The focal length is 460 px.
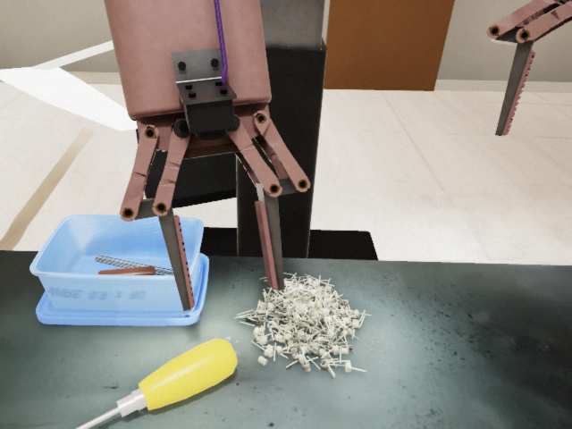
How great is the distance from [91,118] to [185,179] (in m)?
0.30

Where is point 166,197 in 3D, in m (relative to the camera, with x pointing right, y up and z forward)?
(-0.069, 0.010, 0.266)

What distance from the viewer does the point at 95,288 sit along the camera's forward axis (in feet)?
1.02

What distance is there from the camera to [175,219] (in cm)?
27.5

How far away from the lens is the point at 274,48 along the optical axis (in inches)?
27.33

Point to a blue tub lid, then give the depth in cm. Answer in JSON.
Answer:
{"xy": [76, 316], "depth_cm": 32.1}

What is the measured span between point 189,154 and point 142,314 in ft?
0.41

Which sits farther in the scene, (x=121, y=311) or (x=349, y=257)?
(x=349, y=257)

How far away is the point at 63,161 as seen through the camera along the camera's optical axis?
1.33 meters

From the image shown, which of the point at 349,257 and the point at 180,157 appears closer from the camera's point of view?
the point at 180,157

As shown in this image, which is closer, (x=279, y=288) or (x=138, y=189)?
(x=138, y=189)

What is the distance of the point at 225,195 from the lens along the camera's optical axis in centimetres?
121.6

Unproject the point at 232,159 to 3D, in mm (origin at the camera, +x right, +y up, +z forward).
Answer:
(-157, 162, 1357)

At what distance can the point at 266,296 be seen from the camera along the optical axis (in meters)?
0.35

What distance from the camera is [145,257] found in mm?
377

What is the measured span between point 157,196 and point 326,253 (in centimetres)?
97.4

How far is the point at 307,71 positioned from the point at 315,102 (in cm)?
5.1

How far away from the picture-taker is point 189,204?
1185 millimetres
